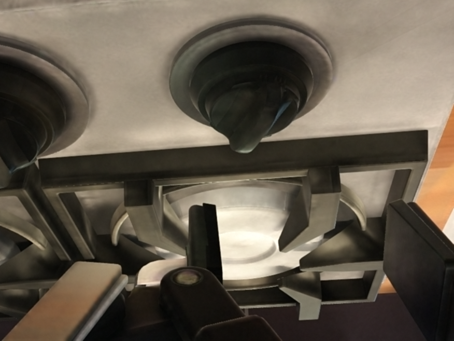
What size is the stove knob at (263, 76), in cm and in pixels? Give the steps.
True span ≈ 3.2 cm
Endpoints: (209, 122), (295, 50)
Apparent span = √((295 − 209)² + (122 − 50)²) = 112 px
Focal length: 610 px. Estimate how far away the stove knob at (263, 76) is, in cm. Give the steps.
Distance = focal length × true span ÷ apparent span = 610 × 3.2 ÷ 112 = 17.4 cm
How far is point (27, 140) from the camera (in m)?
0.18
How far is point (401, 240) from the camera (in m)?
0.16
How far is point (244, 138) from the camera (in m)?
0.18
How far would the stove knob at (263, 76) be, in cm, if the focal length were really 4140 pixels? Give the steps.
Distance = focal length × true span ÷ apparent span = 4140 × 3.2 ÷ 112 = 118.3 cm
